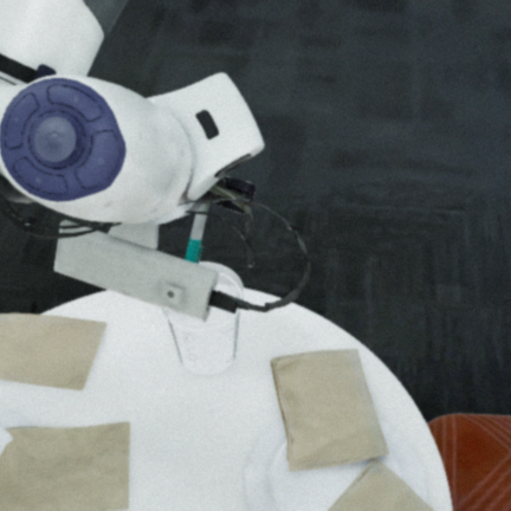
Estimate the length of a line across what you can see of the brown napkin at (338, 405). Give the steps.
True size ≈ 10.3 cm
Endpoints: (281, 415), (372, 400)
Apparent size = sqrt((372 - 281)^2 + (415 - 400)^2) = 92 px
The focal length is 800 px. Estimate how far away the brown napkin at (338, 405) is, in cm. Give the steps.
Distance from the camera = focal length * true size / apparent size = 800 * 10.3 / 92 = 89.6 cm
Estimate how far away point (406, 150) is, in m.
2.35
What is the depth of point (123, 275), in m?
0.62
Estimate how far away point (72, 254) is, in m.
0.63
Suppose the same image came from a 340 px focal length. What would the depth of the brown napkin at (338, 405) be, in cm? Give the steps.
Distance from the camera = focal length * true size / apparent size = 340 * 10.3 / 92 = 38.1 cm
